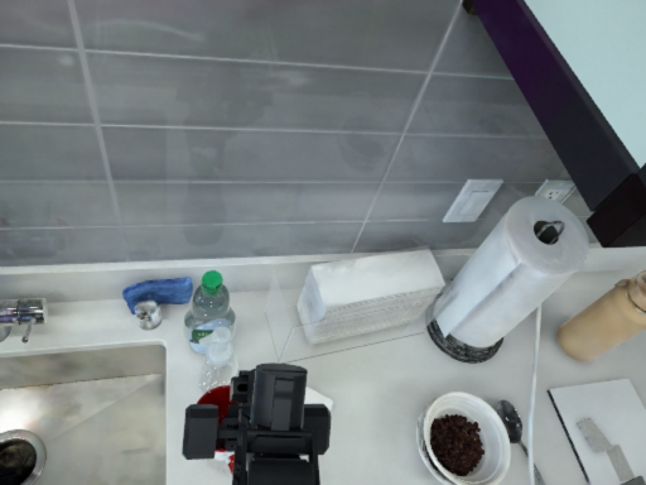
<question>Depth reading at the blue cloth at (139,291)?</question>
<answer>33.1 inches</answer>
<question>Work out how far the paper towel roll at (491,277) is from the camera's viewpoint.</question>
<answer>30.5 inches</answer>
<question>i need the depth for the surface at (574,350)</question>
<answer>39.5 inches</answer>
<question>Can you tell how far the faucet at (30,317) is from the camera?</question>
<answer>30.5 inches</answer>
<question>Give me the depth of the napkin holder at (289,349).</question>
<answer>33.2 inches</answer>
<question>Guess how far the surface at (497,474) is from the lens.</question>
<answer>30.9 inches</answer>
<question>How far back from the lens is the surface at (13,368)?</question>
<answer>33.8 inches</answer>
